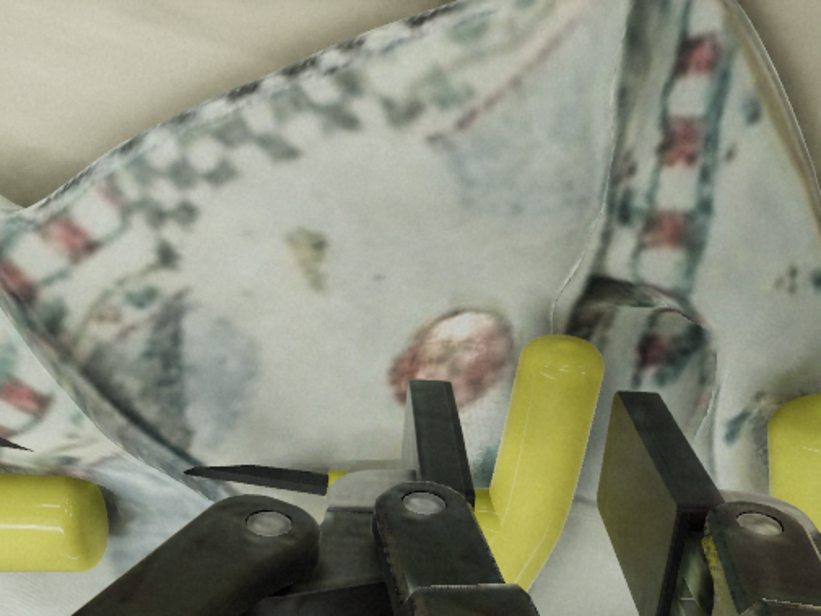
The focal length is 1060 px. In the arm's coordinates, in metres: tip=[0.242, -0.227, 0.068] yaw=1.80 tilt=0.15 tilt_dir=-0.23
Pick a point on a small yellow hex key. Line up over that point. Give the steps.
Small yellow hex key: at (527, 537)
Where the gripper would land: (518, 391)
Gap right in the picture ≈ 0.005 m
Gap up in the picture ≈ -0.030 m
Picture right, in the arm's axes = (cos(yaw), sin(yaw)) = (cos(1.80), sin(1.80)) = (-0.227, 0.974)
Picture up, in the arm's axes = (-sin(yaw), cos(yaw)) = (-0.974, -0.227)
Move = gap right × picture right + gap up × picture up = 0.005 × (-0.227, 0.974) + (-0.030) × (-0.974, -0.227) = (0.028, 0.012) m
Target = tip + move = (0.242, -0.227) + (0.028, 0.012) = (0.270, -0.215) m
Length of the move = √(0.028² + 0.012²) = 0.030 m
Lined up already (within 0.02 m)? 0.030 ≥ 0.02, so no
